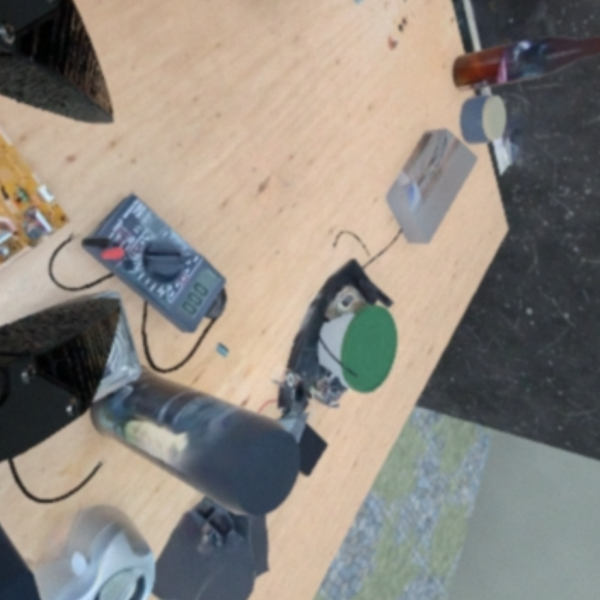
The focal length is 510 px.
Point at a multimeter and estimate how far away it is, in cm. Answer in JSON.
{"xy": [193, 288], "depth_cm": 47.5}
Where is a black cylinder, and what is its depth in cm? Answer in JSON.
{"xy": [237, 440], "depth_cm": 34.0}
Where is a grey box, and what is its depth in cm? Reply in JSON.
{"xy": [433, 174], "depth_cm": 79.0}
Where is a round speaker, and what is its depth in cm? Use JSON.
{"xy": [79, 575], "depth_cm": 40.8}
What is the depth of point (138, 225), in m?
0.450
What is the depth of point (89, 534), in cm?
43.4
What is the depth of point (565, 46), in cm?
75.5
